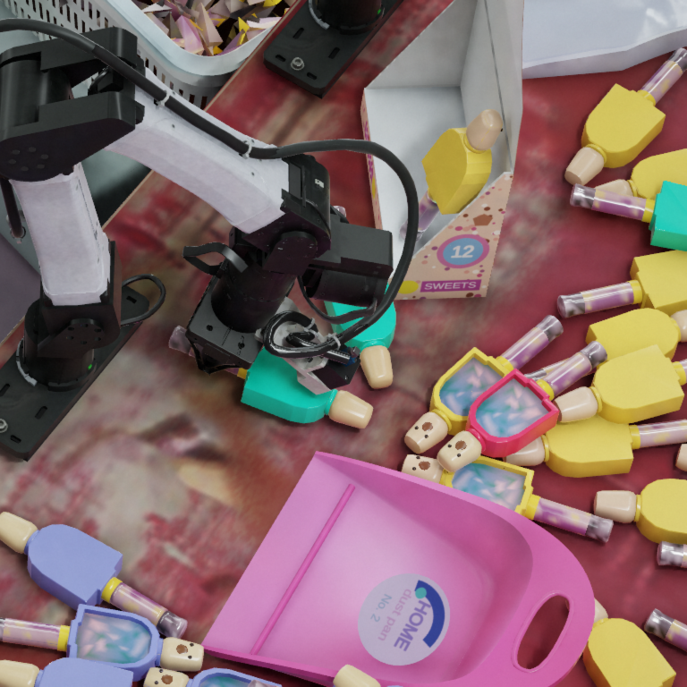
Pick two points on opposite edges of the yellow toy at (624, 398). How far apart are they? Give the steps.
Actual size ≈ 5.9 cm
Endpoints: (613, 358), (631, 422)
Size in pixels = √((631 − 613)² + (422 − 358)²) = 66 px
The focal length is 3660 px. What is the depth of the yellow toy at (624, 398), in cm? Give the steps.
Distance = focal length × actual size / size in pixels = 3660 × 5.9 / 66 = 327.2 cm
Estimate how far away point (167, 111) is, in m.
2.917
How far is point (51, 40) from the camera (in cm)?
292.3
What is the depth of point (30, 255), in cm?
405.7
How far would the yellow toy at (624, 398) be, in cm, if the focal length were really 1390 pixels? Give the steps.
Distance = focal length × actual size / size in pixels = 1390 × 5.9 / 66 = 124.3 cm
